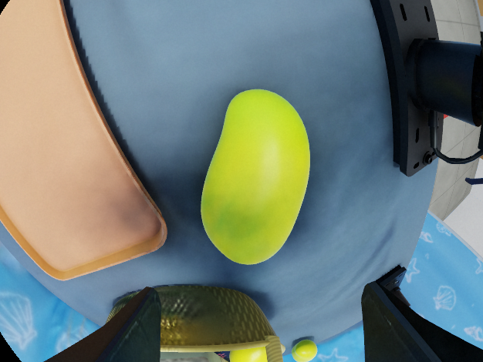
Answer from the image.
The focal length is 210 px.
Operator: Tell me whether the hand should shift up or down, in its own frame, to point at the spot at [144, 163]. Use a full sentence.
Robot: To aim directly at the spot at [144, 163], the end effector must shift, in its own frame, up.
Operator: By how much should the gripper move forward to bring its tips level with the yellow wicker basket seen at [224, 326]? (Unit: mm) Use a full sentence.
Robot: In the gripper's forward direction, the gap from the tips to the yellow wicker basket seen at [224, 326] measures 78 mm.
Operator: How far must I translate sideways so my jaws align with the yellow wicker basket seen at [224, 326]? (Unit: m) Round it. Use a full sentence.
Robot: Relative to the jaws, the side-to-side position of the yellow wicker basket seen at [224, 326] is 0.03 m left.
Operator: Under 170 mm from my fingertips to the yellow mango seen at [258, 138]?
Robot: yes
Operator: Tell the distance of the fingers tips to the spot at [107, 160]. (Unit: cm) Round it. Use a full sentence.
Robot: The spot at [107, 160] lies roughly 14 cm from the fingertips.
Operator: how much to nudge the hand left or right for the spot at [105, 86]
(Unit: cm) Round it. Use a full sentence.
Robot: To line the gripper up with the spot at [105, 86], it needs to move 10 cm left.
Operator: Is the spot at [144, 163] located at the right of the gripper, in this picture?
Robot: no
